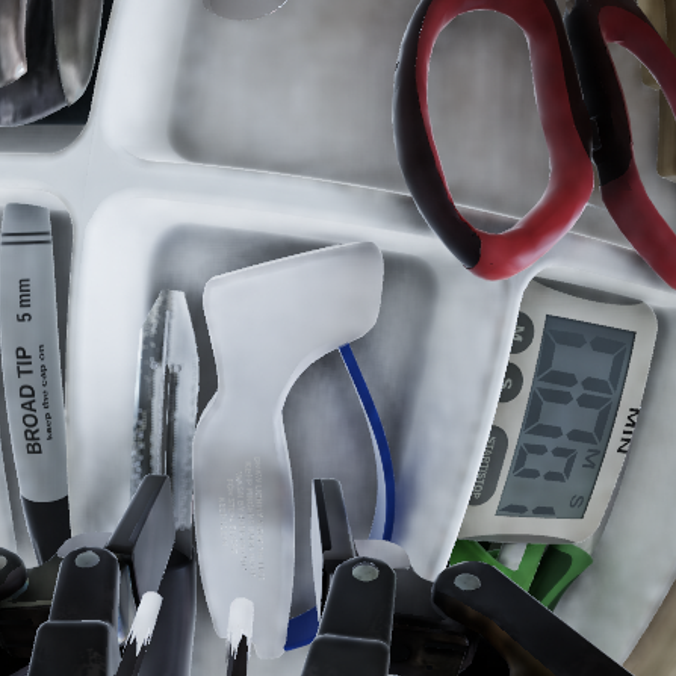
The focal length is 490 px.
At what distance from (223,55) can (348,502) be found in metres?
0.143

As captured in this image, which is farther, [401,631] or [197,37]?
[197,37]

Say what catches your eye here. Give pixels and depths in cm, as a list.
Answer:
- white knife sharpener [325, 310]: 12.0 cm

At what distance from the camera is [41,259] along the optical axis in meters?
0.115

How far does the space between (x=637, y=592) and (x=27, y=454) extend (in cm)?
21.0

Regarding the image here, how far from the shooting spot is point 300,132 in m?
0.127

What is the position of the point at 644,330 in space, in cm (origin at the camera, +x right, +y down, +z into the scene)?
(9.7, -0.2, 13.2)

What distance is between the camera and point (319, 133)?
0.417 ft

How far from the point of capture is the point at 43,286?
116 millimetres

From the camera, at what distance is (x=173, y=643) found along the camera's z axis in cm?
13.6

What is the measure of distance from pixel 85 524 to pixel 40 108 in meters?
0.110

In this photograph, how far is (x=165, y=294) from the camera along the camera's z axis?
0.128 meters

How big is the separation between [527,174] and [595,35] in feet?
0.166

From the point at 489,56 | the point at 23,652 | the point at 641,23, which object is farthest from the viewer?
the point at 489,56

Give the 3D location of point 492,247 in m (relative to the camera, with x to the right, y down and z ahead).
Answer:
(0.028, -0.016, 0.083)

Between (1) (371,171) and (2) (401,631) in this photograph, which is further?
(1) (371,171)

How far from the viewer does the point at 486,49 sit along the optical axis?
126mm

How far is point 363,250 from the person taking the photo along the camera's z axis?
0.118m
